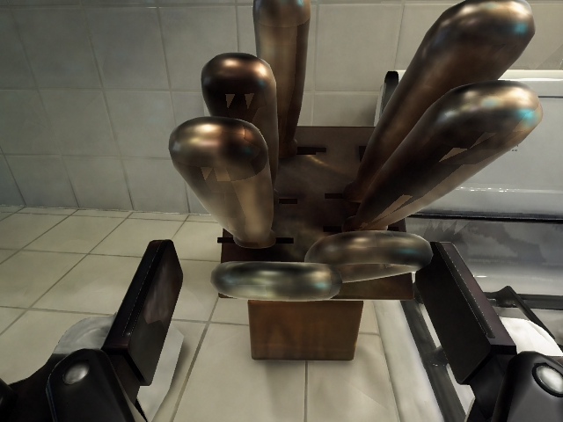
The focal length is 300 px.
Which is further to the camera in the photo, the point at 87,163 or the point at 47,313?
the point at 87,163

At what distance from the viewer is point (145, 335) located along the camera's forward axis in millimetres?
81

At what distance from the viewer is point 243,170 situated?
7.1 centimetres

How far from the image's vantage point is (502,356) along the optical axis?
73mm

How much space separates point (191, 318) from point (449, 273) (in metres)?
0.321

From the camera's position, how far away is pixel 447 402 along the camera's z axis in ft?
0.905

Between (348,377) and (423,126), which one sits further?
(348,377)

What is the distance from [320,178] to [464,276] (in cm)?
11.8

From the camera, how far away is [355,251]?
0.267 feet

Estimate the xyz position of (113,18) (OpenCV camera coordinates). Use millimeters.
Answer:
(-237, -273, 429)

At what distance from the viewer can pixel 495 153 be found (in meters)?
0.075

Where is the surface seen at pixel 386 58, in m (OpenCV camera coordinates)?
(0.147, -0.213, 0.423)

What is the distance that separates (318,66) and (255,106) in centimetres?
39.6

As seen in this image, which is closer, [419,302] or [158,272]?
[158,272]

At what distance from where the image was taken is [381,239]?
0.081m

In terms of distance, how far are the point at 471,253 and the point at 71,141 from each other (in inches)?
26.31

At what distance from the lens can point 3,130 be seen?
1.723 feet
